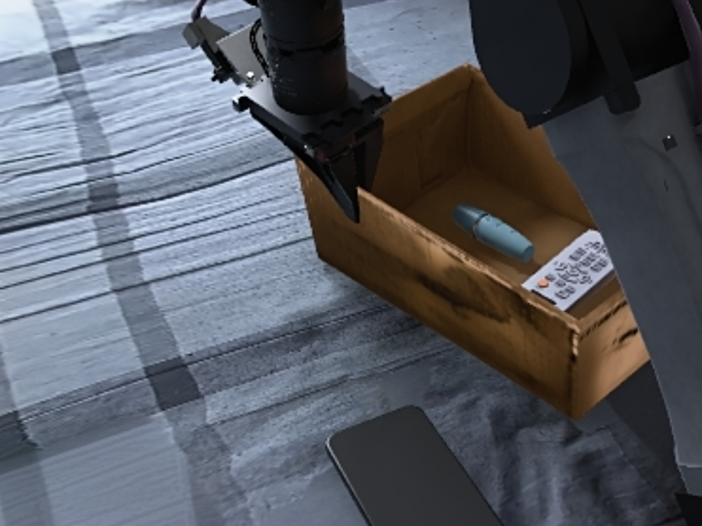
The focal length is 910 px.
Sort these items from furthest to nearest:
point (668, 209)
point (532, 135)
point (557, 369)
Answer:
point (532, 135), point (557, 369), point (668, 209)

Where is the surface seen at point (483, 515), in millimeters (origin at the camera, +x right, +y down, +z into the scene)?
(87, 167, 585)

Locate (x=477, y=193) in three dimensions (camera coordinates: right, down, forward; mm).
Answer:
(125, -68, 894)

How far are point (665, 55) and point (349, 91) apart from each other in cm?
31.5

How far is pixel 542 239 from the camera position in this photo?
831 millimetres

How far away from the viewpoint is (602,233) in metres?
0.42

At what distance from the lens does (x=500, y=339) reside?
0.67 meters

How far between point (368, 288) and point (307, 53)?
0.23m

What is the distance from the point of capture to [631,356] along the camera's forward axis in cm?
67.3

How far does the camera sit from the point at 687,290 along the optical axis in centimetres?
39.1

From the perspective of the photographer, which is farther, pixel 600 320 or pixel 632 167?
pixel 600 320

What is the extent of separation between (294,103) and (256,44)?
0.239 ft

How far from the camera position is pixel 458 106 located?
88.0 cm

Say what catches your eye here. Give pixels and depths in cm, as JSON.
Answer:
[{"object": "light blue cosmetic bottle", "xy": [515, 248], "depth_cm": 79.2}]

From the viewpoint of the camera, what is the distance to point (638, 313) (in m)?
0.42

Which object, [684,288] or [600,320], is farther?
[600,320]

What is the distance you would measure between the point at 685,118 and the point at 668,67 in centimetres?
3.0

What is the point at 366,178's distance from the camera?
28.25 inches
